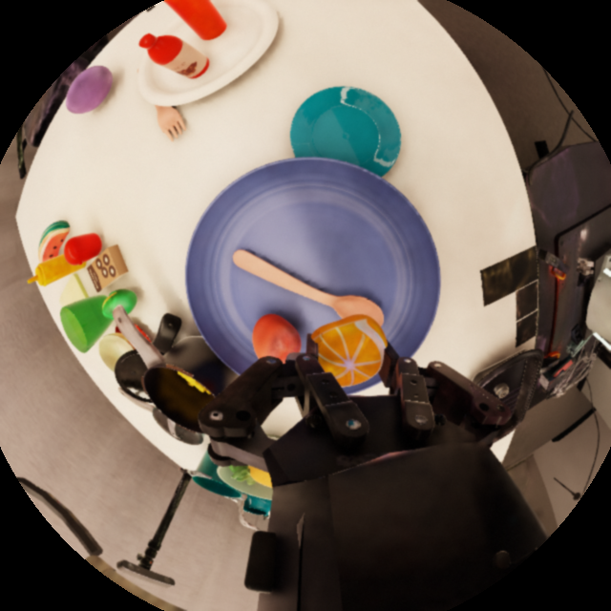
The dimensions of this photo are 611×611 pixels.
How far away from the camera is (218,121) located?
0.569 feet

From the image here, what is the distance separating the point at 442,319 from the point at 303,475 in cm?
24.9

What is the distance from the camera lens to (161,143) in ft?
0.600

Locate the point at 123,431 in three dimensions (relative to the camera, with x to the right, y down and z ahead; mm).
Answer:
(-647, 450, 558)

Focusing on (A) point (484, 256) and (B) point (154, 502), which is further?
(B) point (154, 502)

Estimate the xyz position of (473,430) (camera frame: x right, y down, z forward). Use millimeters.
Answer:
(75, 56, 74)

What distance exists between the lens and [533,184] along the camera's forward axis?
18.1cm

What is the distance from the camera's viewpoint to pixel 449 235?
201 millimetres

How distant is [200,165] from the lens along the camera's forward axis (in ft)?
0.639

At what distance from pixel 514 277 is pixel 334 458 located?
30.2 centimetres

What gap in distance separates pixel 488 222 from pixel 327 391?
0.817ft

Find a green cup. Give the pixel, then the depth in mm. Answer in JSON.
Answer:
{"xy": [88, 322], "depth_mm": 220}

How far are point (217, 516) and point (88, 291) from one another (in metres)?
1.028

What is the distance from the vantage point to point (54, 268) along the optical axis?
191 mm

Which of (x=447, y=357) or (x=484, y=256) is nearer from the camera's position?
(x=484, y=256)

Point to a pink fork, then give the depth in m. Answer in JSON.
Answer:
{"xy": [168, 117], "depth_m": 0.165}

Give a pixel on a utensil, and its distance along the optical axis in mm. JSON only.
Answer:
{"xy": [257, 263], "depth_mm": 222}

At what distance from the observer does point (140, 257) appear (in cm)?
24.5

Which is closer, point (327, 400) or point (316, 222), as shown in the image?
point (327, 400)

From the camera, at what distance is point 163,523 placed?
354mm
